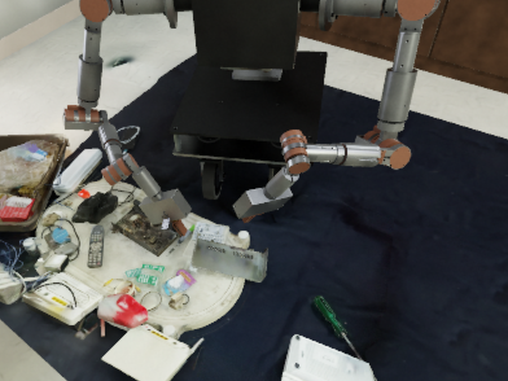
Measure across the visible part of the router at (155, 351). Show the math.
Real size ≈ 19.7 cm
Endpoints: (128, 330), (178, 369)
Size in pixels = √((178 - 128)² + (369 - 330)²) = 63 px
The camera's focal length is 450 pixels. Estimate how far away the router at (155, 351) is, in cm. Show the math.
Distance = focal length × real size / size in pixels = 450 × 19.7 / 63 = 140.7 cm
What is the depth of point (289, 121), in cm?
142.2
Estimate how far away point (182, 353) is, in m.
1.292
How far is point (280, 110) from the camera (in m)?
1.460
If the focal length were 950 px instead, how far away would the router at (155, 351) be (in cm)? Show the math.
Distance = focal length × real size / size in pixels = 950 × 19.7 / 63 = 297.1 cm
